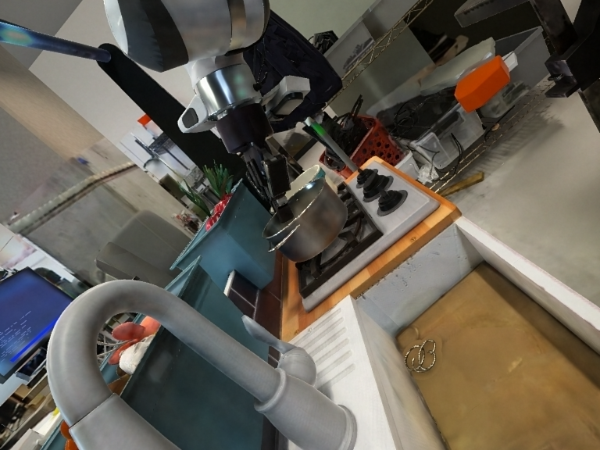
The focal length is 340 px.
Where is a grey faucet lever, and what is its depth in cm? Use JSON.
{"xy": [297, 357], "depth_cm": 29.0}
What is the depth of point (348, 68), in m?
1.245
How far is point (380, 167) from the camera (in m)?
0.616
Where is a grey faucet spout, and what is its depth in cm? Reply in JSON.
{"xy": [69, 344], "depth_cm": 15.6}
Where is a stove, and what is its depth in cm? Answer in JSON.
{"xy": [394, 210], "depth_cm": 45.4}
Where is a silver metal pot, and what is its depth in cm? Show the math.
Location: (311, 226)
Edge pixels: (279, 251), (336, 194)
Size in pixels = sqrt((336 - 279)^2 + (251 - 194)^2) = 81 px
Real size: about 10.9 cm
Depth = focal length * real size / size in pixels = 340 * 10.9 / 81 = 45.8 cm
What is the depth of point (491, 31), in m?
1.683
